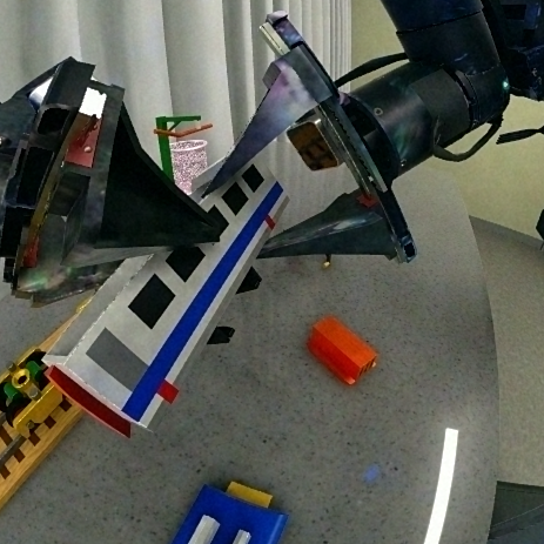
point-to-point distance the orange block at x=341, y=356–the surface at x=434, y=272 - 22.4 centimetres
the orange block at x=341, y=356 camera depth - 24.9 centimetres
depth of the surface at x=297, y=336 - 29.2 centimetres
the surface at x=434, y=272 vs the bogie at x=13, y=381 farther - The surface at x=434, y=272
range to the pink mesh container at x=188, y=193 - 58.9 centimetres
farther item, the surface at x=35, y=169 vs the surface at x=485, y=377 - The surface at x=485, y=377
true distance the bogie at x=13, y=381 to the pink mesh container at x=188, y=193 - 48.7 centimetres
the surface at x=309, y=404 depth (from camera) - 23.1 centimetres
